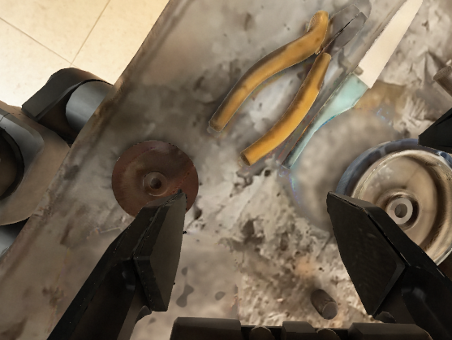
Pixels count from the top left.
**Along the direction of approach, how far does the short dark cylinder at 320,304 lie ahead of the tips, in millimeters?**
5 mm

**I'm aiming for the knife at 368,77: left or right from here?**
Right

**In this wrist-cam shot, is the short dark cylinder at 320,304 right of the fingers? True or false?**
True

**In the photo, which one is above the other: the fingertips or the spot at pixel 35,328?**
The fingertips

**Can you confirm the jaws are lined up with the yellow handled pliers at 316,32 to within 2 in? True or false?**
False

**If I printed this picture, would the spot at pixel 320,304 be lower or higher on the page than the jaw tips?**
Lower

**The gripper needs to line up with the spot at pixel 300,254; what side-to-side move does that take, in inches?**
Right by 1.8 in

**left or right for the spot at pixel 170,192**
Left

